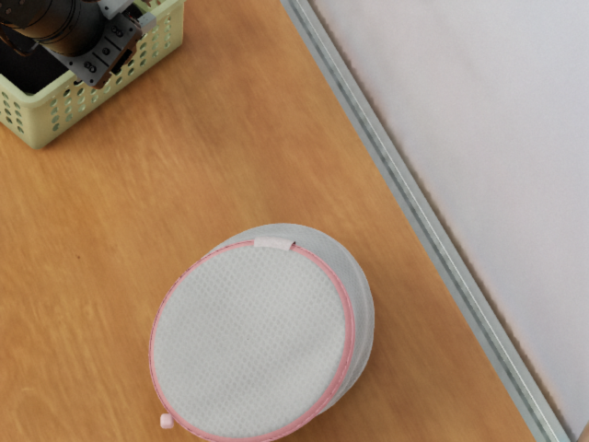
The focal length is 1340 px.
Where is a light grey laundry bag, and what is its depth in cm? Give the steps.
Location: (258, 297)
Opposite edges: (150, 332), (373, 332)
Apparent size = 373 − 150 = 223 px
Real size ≈ 17.9 cm
Distance = focal length × real size / apparent size = 1340 × 17.9 / 223 = 107.6 cm
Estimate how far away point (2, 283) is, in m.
1.158
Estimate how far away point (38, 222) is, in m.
1.195
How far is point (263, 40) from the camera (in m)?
1.331
